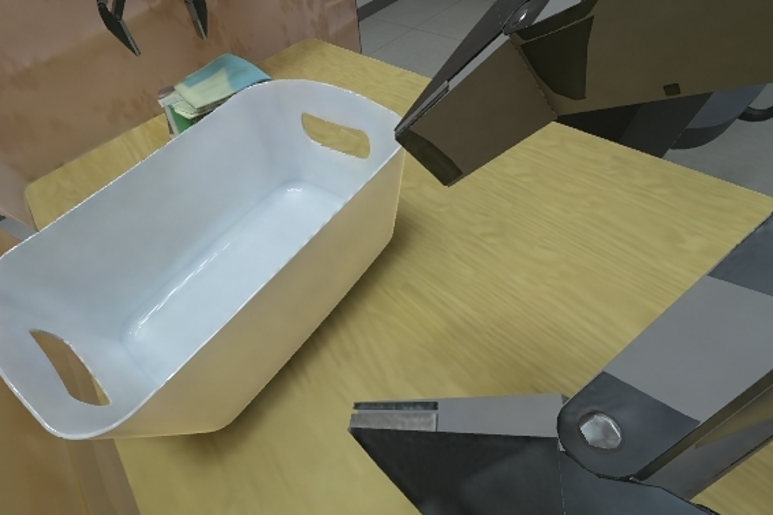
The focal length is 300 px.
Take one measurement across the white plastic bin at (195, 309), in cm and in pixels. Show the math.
Real span: about 22.5 cm
Edge pixels: (141, 161), (282, 365)
Span in pixels = sqrt((282 - 141)^2 + (365 - 161)^2) = 248 px
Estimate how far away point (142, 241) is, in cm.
29.9
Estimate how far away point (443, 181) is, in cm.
11.0
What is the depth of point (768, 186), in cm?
115.8
